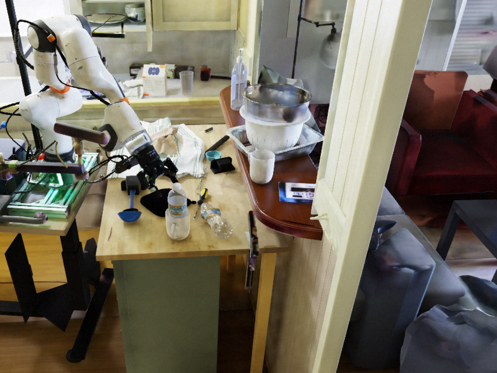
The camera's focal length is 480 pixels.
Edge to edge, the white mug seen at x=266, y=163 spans 0.08 m.
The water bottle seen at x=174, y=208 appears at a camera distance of 1.58 m.
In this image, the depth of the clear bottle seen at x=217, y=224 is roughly 1.65 m.
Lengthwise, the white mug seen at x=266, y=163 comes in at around 0.12 m.
